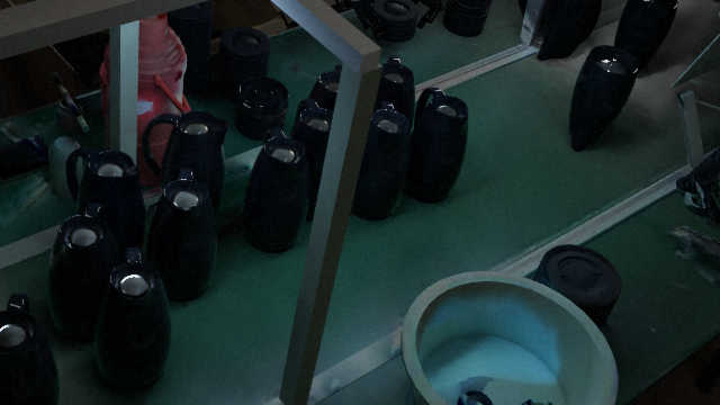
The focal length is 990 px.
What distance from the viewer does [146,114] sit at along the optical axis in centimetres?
190.5

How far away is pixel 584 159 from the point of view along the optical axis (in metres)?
2.346

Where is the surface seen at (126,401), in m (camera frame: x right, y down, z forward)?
(-0.390, 0.332, 1.661)

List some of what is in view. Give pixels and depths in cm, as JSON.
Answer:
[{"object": "jug", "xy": [181, 255], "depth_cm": 174.1}]

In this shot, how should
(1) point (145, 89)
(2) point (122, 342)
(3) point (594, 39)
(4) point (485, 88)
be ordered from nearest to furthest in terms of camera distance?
(2) point (122, 342) → (1) point (145, 89) → (4) point (485, 88) → (3) point (594, 39)

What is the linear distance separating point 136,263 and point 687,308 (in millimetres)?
1132

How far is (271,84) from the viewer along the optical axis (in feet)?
7.276

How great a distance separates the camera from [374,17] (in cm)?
234.5

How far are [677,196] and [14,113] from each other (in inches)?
68.98

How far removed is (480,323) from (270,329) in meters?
0.393

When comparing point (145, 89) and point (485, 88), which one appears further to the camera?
point (485, 88)

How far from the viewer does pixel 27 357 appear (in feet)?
4.746

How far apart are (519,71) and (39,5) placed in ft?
5.235

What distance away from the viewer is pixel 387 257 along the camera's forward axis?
2005 mm

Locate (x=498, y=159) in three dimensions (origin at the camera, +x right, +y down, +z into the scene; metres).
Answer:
(0.320, -0.100, 2.292)

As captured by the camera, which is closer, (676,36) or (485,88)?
(485,88)

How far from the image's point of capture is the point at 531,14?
8.497 feet

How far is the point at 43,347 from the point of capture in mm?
1475
